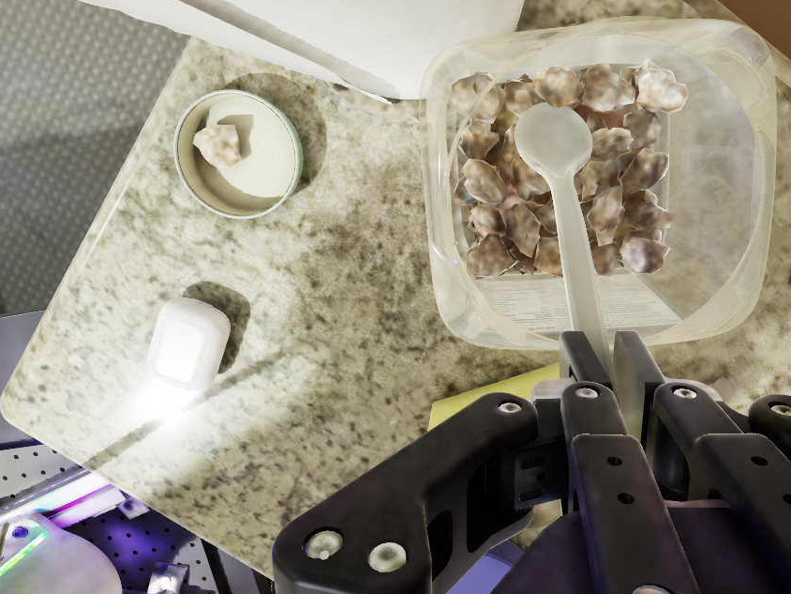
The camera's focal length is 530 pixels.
Input: fingers -> the lumpy chunk @ <615, 86>: lateral, vertical, depth? Report lengths in m. Round it.
Output: 0.03 meters right, 0.09 meters up, 0.12 meters forward
Input: From the wrist camera view, how far is the small white case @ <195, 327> from the fingertips? Report lengths in m. Round it.
Output: roughly 0.27 meters
